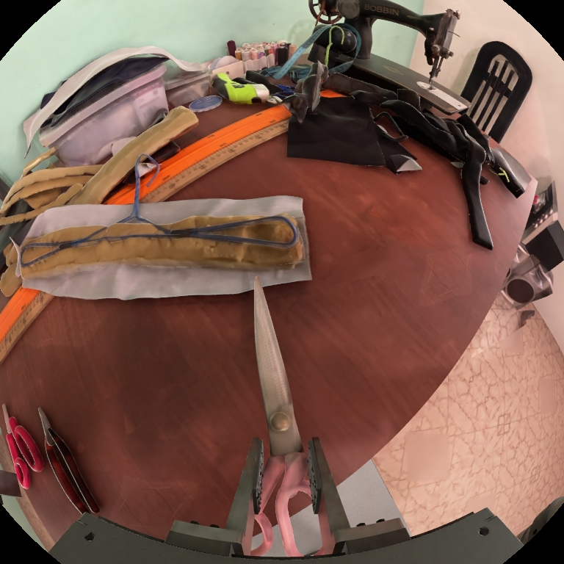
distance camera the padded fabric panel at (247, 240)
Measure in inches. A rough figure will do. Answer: 9
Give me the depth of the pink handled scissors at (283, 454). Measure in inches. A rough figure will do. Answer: 5
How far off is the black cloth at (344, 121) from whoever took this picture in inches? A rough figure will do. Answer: 14
